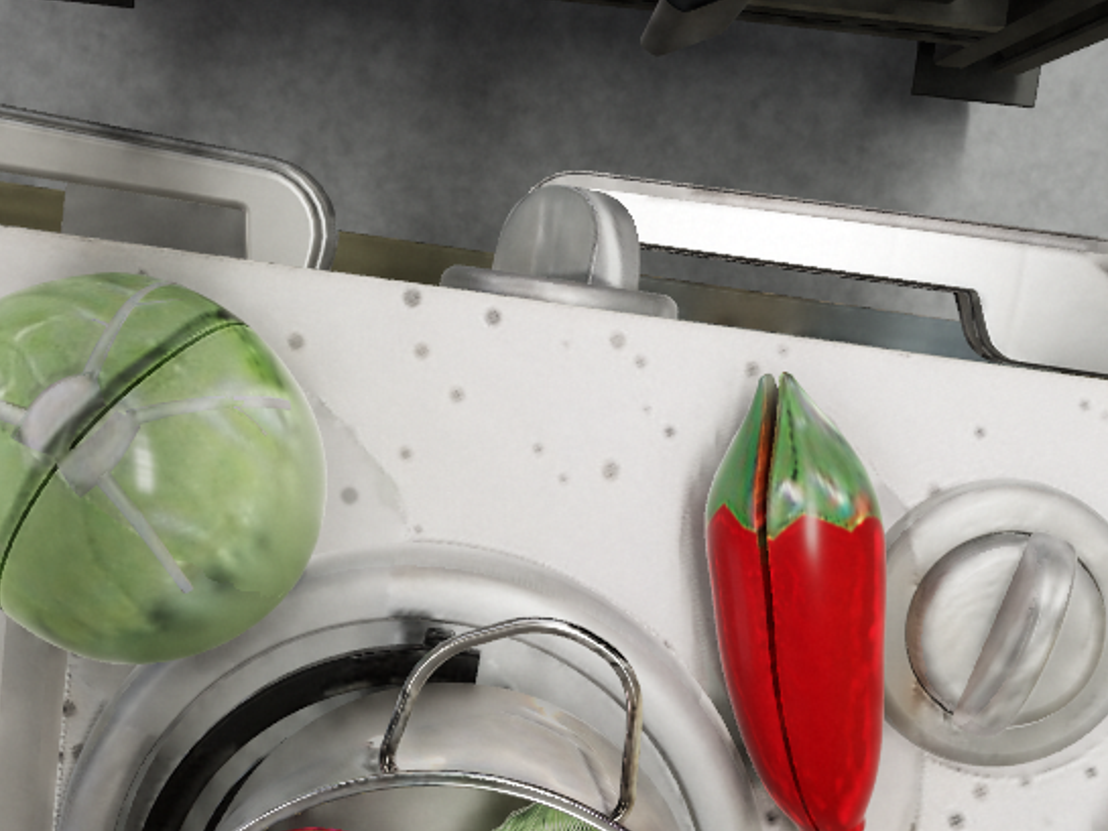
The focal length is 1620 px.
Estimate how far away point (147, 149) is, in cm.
41.0
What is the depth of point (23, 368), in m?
0.24
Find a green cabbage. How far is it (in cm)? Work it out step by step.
Pixel: (169, 488)
Endpoints: (14, 541), (310, 409)
Apparent span = sqrt((310 - 14)^2 + (541 - 409)^2) = 324 px
Actual span: about 4.9 cm
Depth = focal length * actual span / apparent span = 1620 * 4.9 / 324 = 24.5 cm
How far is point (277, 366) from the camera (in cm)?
25.4
